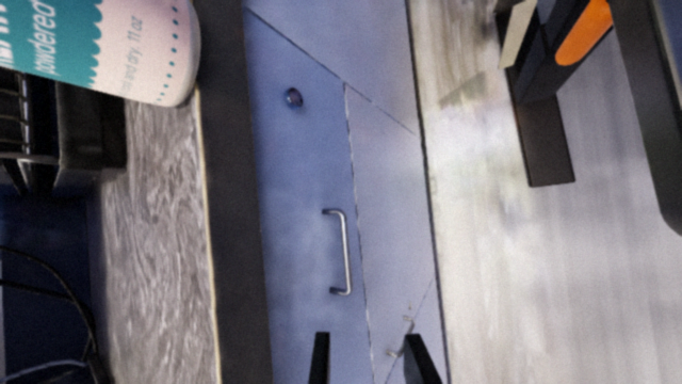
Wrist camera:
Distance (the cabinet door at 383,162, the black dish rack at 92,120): 40.2cm.
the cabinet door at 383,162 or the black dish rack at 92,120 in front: The black dish rack.
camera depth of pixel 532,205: 66.9cm.
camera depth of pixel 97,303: 40.0cm.
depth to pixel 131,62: 10.0cm.
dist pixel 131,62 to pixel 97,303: 57.0cm.
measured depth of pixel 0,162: 18.8cm.
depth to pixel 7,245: 37.7cm.
